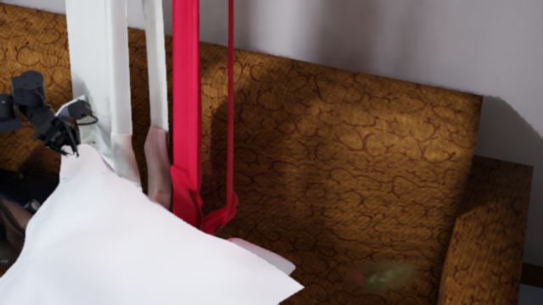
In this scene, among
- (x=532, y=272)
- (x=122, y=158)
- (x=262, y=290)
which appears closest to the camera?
(x=262, y=290)

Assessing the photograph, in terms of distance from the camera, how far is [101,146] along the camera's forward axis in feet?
10.897

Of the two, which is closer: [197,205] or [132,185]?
[132,185]

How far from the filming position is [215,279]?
2756 millimetres

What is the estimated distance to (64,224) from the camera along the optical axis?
2813 millimetres

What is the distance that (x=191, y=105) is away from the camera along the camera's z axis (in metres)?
2.837

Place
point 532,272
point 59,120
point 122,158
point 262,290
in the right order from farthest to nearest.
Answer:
point 532,272, point 122,158, point 59,120, point 262,290

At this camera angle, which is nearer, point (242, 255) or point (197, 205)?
point (242, 255)

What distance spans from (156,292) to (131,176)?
55.8 centimetres

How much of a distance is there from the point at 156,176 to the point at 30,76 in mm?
497

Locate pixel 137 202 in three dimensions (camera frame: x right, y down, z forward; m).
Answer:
(-0.282, 0.104, 2.831)

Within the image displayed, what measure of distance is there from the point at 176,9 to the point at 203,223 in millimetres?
647

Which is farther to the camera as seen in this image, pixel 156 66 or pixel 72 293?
pixel 156 66

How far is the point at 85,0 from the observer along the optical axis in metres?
2.908

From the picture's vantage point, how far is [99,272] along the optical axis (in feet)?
9.088

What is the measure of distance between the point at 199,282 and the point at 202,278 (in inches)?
0.40

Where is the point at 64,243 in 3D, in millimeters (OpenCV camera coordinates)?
(-428, 189, 2789)

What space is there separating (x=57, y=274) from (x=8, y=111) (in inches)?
17.31

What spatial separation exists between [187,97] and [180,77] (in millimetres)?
60

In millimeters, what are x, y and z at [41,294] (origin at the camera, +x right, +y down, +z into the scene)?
(-482, 297, 2818)

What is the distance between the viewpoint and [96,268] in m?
2.771

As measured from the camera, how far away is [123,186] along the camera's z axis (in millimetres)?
2865

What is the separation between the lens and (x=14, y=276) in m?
2.817
